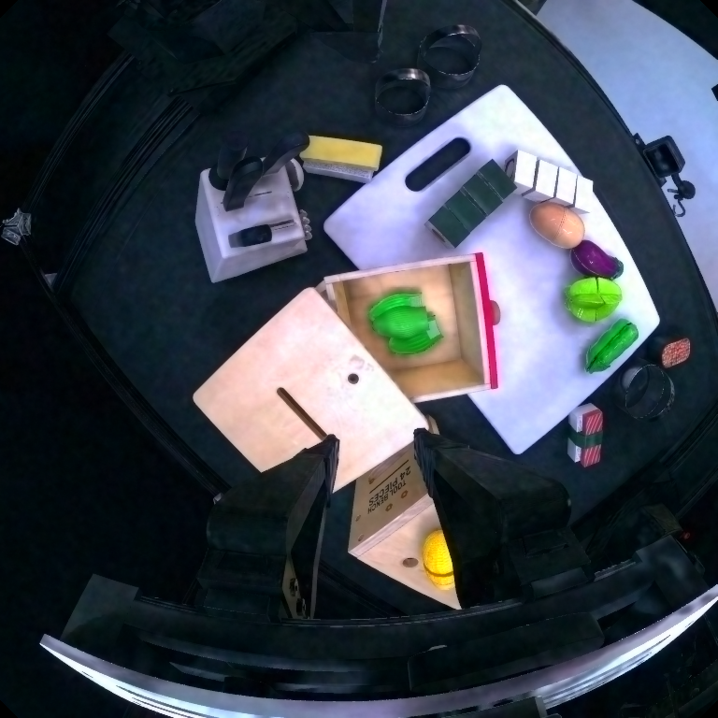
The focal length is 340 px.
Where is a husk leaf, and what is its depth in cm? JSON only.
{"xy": [409, 343], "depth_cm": 35.1}
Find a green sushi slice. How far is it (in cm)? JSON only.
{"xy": [459, 204], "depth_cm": 28.3}
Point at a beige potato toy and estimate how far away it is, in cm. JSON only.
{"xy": [570, 220], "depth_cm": 27.1}
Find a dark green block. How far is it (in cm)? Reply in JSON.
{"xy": [491, 170], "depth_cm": 27.1}
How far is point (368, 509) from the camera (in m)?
0.332
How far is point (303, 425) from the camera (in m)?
0.279
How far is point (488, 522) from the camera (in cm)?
7.6
